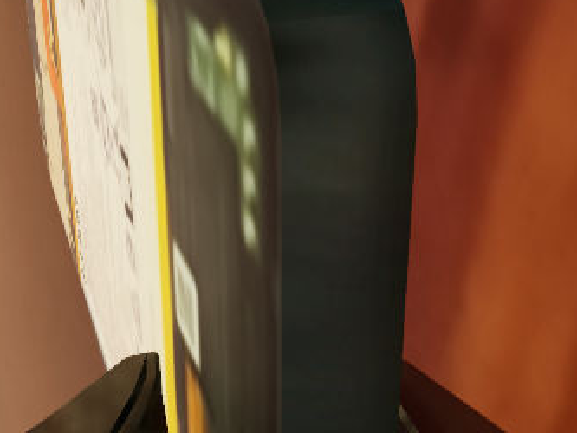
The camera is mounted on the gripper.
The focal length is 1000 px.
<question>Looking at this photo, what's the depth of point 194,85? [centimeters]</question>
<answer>about 8.1 centimeters</answer>
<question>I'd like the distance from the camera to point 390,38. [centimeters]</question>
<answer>about 6.2 centimeters</answer>
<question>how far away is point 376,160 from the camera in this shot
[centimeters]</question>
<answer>about 6.3 centimeters</answer>
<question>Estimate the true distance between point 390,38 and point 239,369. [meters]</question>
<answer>about 0.031 meters</answer>
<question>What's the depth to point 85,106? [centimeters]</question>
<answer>about 15.7 centimeters</answer>
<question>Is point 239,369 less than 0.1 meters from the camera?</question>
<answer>yes</answer>
